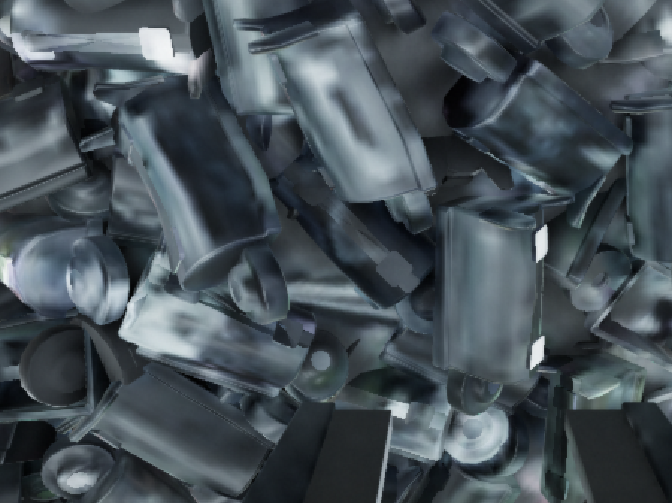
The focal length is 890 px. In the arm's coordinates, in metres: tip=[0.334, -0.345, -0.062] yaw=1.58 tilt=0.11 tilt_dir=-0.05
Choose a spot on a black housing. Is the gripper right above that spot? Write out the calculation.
Black housing: at (469, 342)
Going straight down, the gripper lands at: (474, 392)
Offset right in the picture ≈ -0.001 m
Offset up in the picture ≈ 0.011 m
Picture right, in the arm's axes = (cos(yaw), sin(yaw)) = (cos(1.58), sin(1.58)) = (-0.009, 1.000)
Picture up, in the arm's axes = (-sin(yaw), cos(yaw)) = (-1.000, -0.009)
Move = offset right · picture right + offset up · picture up = -0.001 · (-0.009, 1.000) + 0.011 · (-1.000, -0.009) = (-0.011, -0.001) m
New position = tip + move = (0.334, -0.345) + (-0.011, -0.001) = (0.323, -0.346) m
Distance to move = √((-0.011)² + (-0.001)²) = 0.011 m
Lined up (within 0.02 m)? 0.011 < 0.02, so yes
